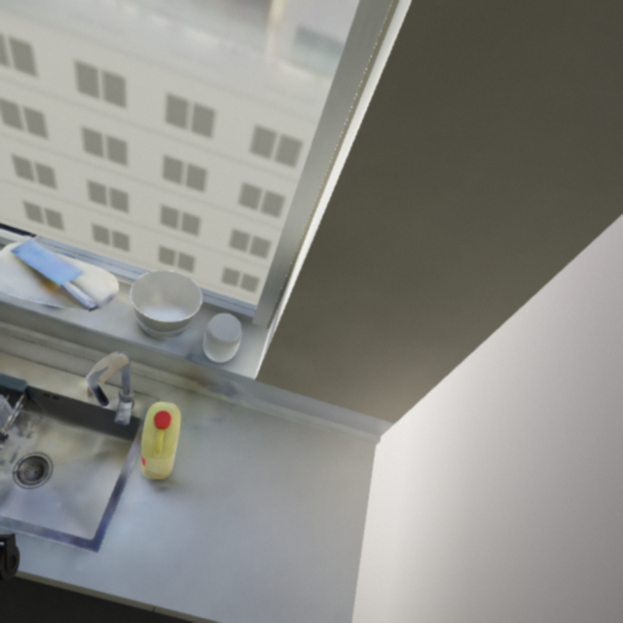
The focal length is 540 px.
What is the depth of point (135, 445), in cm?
158.3
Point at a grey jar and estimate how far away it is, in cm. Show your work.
Pixel: (220, 325)
Edges: (204, 337), (241, 337)
Span in the image = 241 - 204 = 37 px
True span: about 10.3 cm
Depth = focal length * true span / span in the image = 540 * 10.3 / 37 = 150.3 cm
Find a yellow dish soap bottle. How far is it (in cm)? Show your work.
Pixel: (157, 466)
Edges: (142, 437), (177, 443)
Span in the image = sqrt((177 - 142)^2 + (443 - 437)^2) = 36 px
True span: about 8.7 cm
Depth = focal length * true span / span in the image = 540 * 8.7 / 36 = 130.5 cm
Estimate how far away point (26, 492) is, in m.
1.633
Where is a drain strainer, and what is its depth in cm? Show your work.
Pixel: (30, 467)
Edges: (33, 456), (33, 484)
Span in the image = 484 - 456 = 28 px
True span: about 8.4 cm
Depth = focal length * true span / span in the image = 540 * 8.4 / 28 = 162.0 cm
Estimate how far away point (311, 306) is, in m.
1.255
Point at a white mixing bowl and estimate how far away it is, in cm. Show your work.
Pixel: (167, 301)
Edges: (131, 301), (202, 301)
Span in the image = 202 - 131 = 71 px
True span: about 19.9 cm
Depth = focal length * true span / span in the image = 540 * 19.9 / 71 = 151.4 cm
